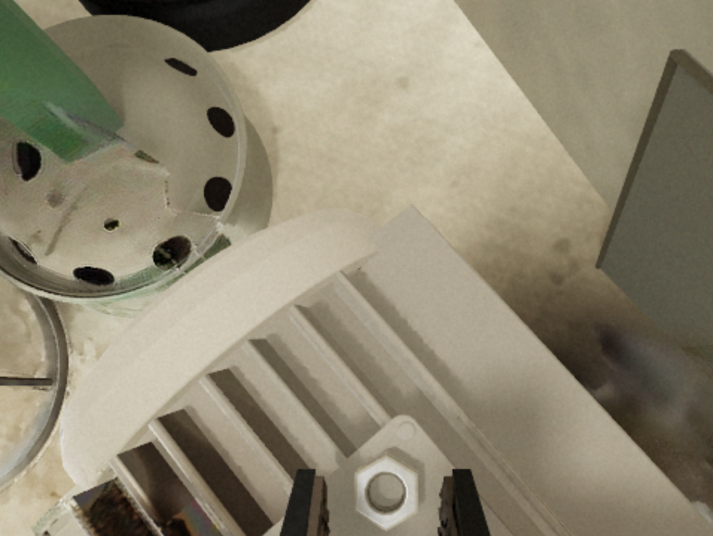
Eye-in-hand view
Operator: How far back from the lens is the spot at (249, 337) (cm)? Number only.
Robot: 18.9
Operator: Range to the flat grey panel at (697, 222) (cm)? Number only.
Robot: 93.9
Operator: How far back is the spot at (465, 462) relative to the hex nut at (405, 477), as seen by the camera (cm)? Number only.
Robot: 4.0
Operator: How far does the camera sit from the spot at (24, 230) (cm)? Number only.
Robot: 121.1
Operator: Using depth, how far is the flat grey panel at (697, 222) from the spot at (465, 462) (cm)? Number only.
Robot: 91.0
